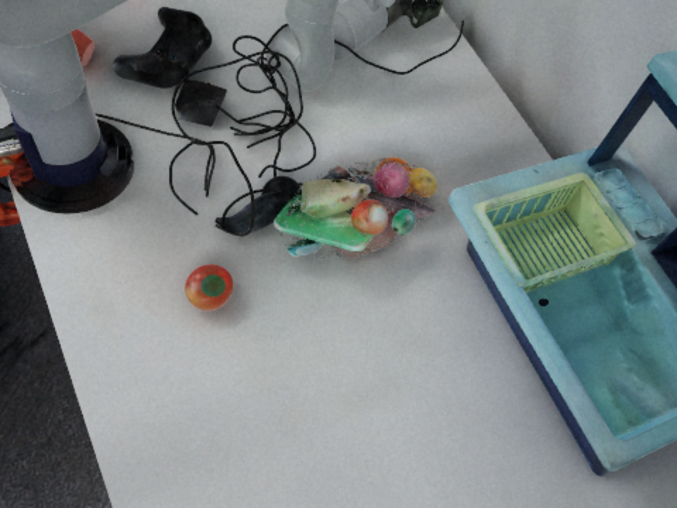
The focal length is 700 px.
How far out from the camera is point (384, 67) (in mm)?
1152

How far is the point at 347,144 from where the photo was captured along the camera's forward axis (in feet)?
3.485

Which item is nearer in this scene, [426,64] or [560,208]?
[560,208]

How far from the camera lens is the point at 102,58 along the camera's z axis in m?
1.086

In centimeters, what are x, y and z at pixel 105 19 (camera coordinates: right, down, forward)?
(-37.1, -37.4, 112.7)

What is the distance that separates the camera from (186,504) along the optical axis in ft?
2.574

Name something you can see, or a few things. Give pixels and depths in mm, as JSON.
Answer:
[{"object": "black game controller", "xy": [172, 52], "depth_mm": 1053}, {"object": "small black box", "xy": [191, 102], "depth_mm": 1007}, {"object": "red tomato", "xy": [203, 294], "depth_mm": 863}, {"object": "blue toy sink", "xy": [662, 377], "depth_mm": 914}, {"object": "toy dish rack", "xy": [605, 240], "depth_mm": 937}]

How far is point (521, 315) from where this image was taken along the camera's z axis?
2.740 ft

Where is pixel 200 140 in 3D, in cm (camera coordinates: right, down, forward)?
(-19.9, -16.5, 102.2)

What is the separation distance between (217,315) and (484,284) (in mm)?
367

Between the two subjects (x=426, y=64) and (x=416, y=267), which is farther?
(x=426, y=64)

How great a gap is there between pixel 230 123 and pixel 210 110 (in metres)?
0.043

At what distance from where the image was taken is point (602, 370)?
91.6 cm

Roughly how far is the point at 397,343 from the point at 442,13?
642 mm

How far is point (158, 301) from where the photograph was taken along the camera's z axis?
90.0 centimetres

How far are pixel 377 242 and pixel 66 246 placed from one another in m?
0.408

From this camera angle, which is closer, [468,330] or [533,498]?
[533,498]

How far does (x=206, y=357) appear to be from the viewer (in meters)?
0.871
